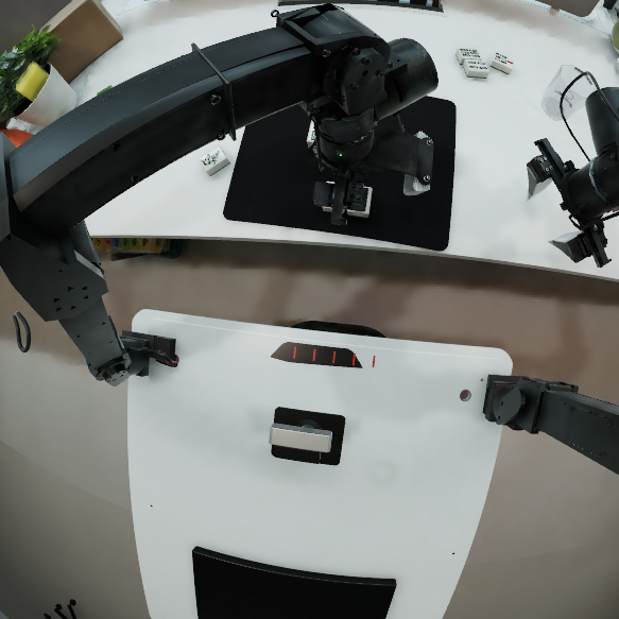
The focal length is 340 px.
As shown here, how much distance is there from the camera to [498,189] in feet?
1.552

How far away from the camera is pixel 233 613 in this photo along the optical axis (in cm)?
47.6

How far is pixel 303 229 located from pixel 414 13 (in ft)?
1.833

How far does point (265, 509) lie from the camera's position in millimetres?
503

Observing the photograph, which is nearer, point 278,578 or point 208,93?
point 208,93

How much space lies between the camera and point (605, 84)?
0.432 m

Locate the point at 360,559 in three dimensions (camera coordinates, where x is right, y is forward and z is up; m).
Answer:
(0.085, 0.478, -0.441)

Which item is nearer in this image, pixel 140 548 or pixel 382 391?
pixel 382 391

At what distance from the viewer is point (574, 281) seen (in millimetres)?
1118

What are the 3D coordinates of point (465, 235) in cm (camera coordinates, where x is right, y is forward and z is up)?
(24.4, 48.0, 11.6)

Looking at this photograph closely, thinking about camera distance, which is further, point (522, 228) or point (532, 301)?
point (532, 301)

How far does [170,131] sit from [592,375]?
1661 mm

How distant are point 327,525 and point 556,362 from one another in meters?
1.185

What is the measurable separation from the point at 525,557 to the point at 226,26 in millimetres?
2297

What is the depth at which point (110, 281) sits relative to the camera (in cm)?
139.7

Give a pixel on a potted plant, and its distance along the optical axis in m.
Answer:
(34, 83), 0.454 m

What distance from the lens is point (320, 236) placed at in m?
0.511

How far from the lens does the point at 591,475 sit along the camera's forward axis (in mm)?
1065
